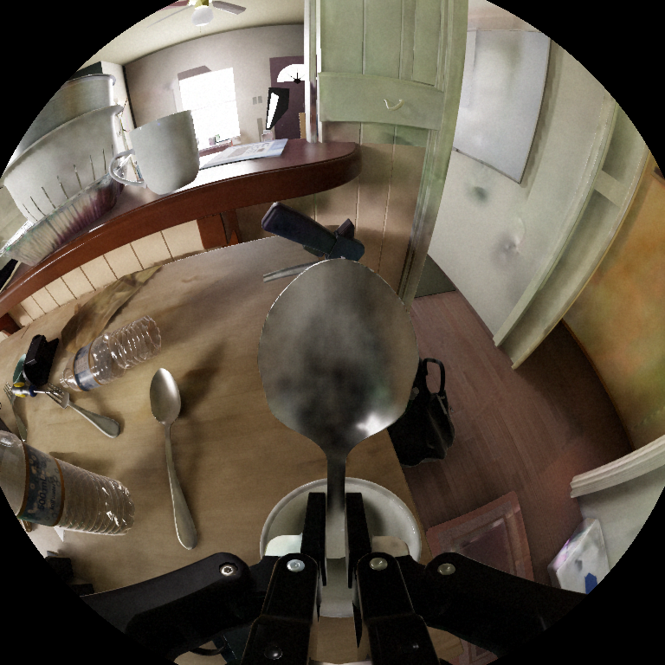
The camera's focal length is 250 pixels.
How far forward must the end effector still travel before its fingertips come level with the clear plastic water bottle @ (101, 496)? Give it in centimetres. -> Roughly 3.0 centimetres.
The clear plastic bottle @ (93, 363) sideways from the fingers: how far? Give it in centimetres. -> Roughly 29.8 centimetres left for the clear plastic bottle @ (93, 363).
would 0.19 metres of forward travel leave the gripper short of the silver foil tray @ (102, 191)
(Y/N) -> N
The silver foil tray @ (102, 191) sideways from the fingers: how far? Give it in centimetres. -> My estimate is 31.4 centimetres left.
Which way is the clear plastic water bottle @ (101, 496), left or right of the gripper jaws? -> Left for the clear plastic water bottle @ (101, 496).
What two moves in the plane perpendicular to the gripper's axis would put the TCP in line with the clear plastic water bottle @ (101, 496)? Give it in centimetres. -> To line the gripper up with the clear plastic water bottle @ (101, 496) in its own frame, it should move 20.4 centimetres left and 6.7 centimetres down.
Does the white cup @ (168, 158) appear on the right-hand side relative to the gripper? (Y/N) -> N
